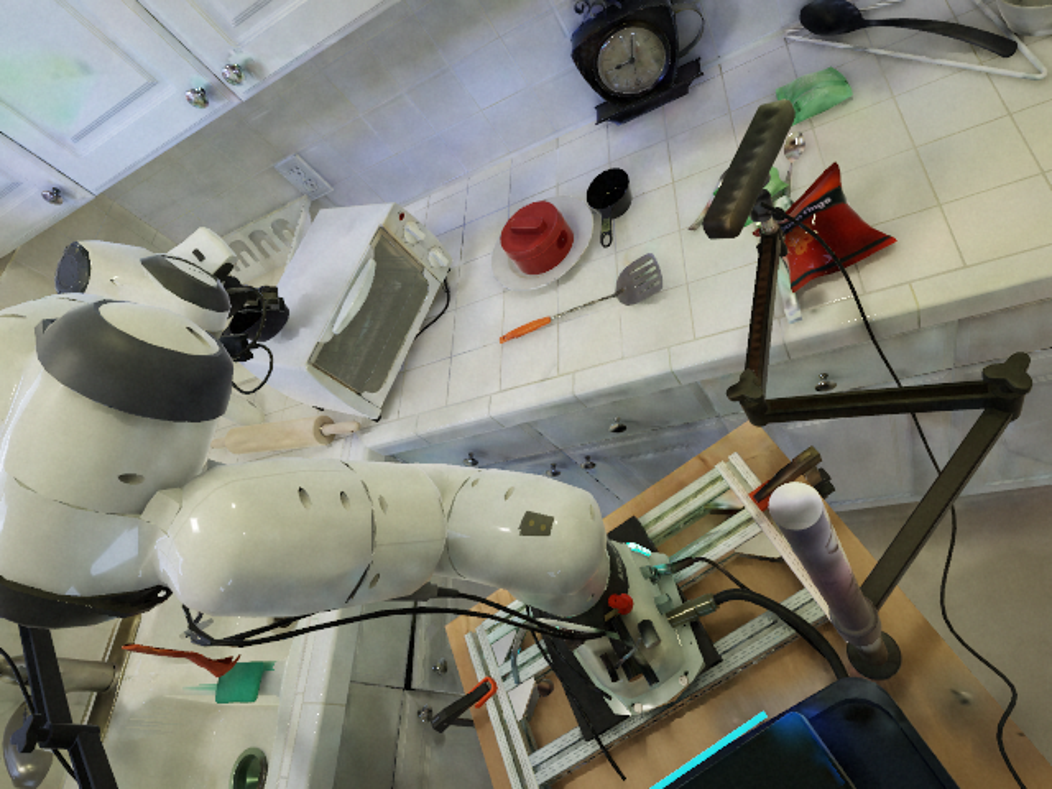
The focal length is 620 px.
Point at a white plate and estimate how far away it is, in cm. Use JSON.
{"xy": [582, 227], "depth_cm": 109.9}
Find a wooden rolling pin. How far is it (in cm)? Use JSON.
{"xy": [268, 436], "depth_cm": 123.0}
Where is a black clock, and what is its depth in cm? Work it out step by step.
Position in the image: (635, 56)
Edges: (574, 63), (699, 63)
Size in pixels = 699 − 574 = 125 px
Physical size ≈ 23.3 cm
Distance from the camera = focal length × physical size ÷ size in pixels = 620 × 23.3 ÷ 125 = 115.6 cm
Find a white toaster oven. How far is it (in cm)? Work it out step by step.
Position in the image: (352, 327)
Edges: (304, 404), (397, 204)
Size in pixels = √((397 − 304)² + (404 − 204)²) = 221 px
Physical size ≈ 40.9 cm
Distance from the camera = focal length × physical size ÷ size in pixels = 620 × 40.9 ÷ 221 = 114.7 cm
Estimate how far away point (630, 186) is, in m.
1.076
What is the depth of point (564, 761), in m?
0.810
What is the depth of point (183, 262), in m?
0.752
